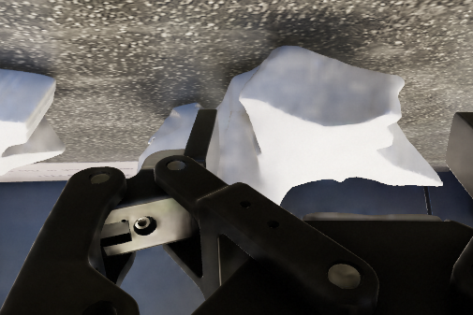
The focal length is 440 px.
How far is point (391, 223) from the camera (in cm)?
9.9
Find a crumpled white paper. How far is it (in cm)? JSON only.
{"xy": [308, 98], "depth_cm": 18.8}
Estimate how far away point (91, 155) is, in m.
0.49
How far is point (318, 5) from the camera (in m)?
0.20
